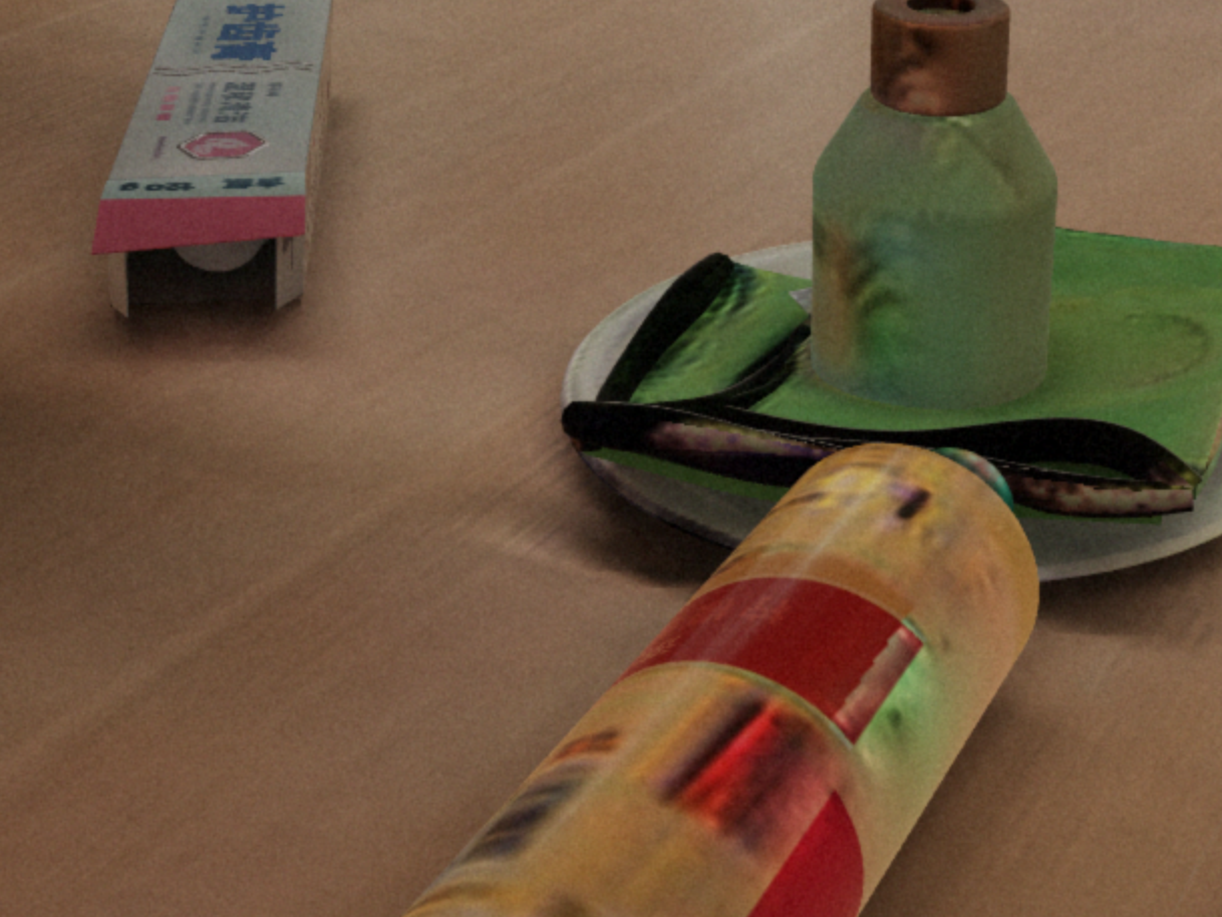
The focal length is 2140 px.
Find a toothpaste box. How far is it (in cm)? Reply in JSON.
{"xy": [199, 113], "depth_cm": 68.3}
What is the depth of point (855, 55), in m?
0.891
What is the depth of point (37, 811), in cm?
43.2
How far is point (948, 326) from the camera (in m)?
0.546
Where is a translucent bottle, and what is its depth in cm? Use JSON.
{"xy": [907, 308], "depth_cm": 54.4}
